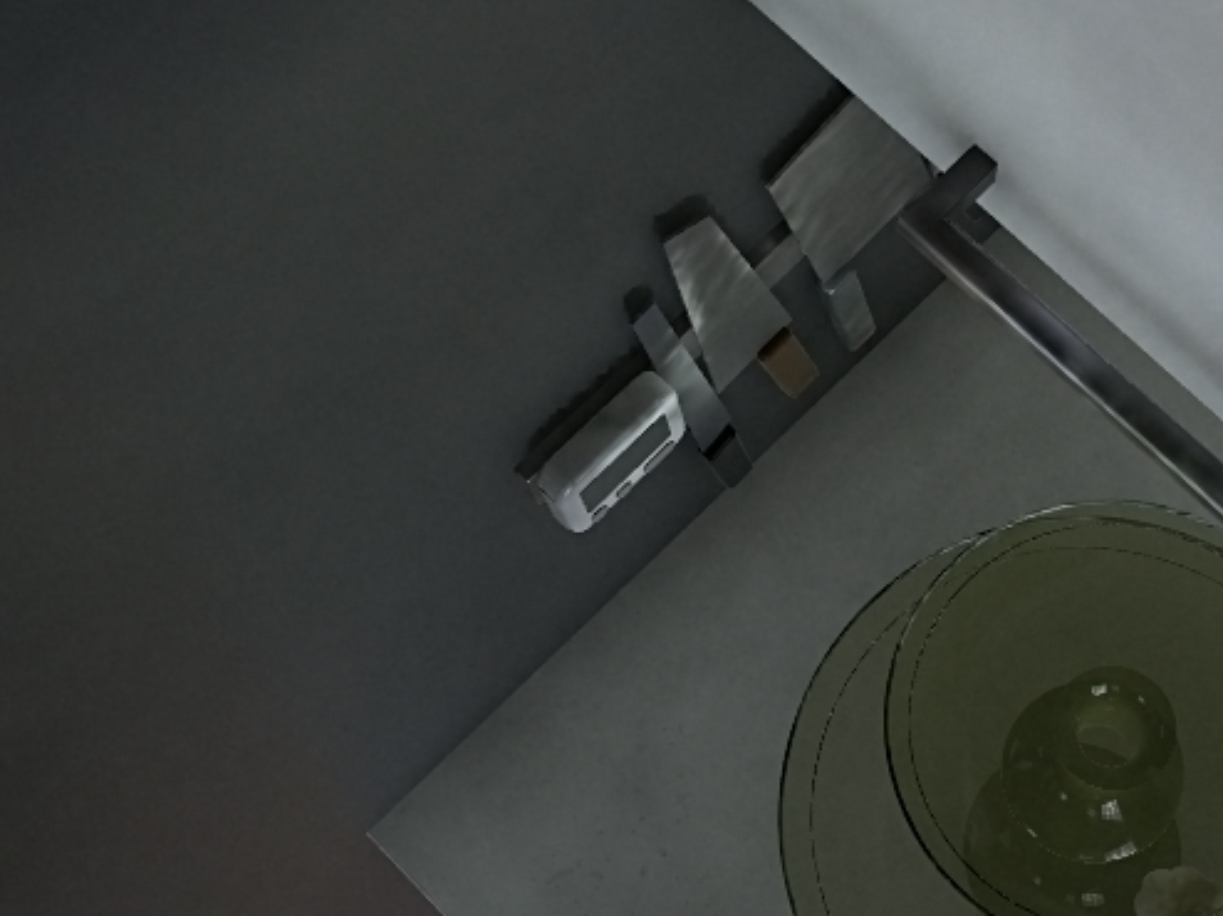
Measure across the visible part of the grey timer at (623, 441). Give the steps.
True size ≈ 7.6 cm
Edges: (552, 510), (675, 392)
Size in pixels = √((675 - 552)² + (510 - 392)²) = 170 px
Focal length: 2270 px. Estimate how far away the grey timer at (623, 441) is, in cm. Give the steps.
Distance from the camera = focal length × true size / size in pixels = 2270 × 7.6 / 170 = 101.5 cm
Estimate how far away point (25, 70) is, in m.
0.556
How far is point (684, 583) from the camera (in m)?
1.274
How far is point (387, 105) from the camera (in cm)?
69.9
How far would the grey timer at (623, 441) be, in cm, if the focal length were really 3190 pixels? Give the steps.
Distance from the camera = focal length × true size / size in pixels = 3190 × 7.6 / 170 = 142.6 cm
